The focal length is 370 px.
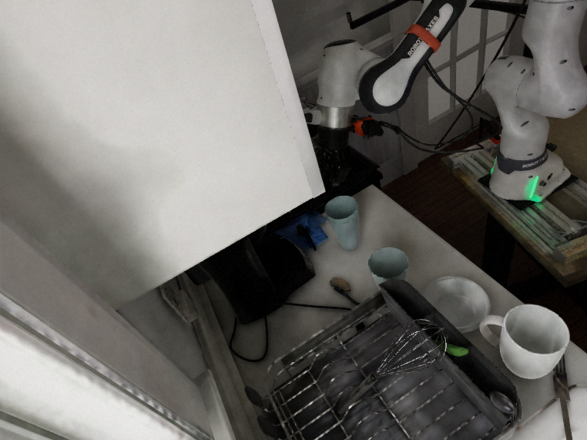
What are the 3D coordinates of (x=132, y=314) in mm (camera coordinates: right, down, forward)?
(-238, 139, 545)

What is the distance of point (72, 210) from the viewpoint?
0.38m

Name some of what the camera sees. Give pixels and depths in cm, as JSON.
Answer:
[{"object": "blue cloth", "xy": [286, 230], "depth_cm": 113.4}, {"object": "metal whisk", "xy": [369, 381], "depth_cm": 68.7}, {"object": "pale teal cup", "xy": [347, 207], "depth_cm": 101.1}, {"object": "fork", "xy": [561, 388], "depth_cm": 66.9}, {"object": "white mug", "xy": [531, 327], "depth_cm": 70.2}]

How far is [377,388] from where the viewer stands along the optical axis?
0.76 meters

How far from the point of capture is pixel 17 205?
351mm

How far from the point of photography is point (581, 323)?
62.64 inches

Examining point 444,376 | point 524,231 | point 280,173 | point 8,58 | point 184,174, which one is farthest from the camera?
point 524,231

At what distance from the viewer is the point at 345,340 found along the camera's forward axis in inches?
34.06

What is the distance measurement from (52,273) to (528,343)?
80.9 cm

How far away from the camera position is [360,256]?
1.02 meters

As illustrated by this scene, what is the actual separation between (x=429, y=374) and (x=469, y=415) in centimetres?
9.7

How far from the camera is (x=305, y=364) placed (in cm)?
85.2

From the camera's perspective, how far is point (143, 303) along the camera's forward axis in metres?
0.62

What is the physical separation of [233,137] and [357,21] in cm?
112.1

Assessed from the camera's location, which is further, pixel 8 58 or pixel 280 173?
pixel 280 173

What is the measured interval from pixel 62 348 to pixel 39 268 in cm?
7.4

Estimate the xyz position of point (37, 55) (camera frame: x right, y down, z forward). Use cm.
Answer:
(-20.5, -13.2, 29.6)

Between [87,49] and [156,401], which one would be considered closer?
[87,49]
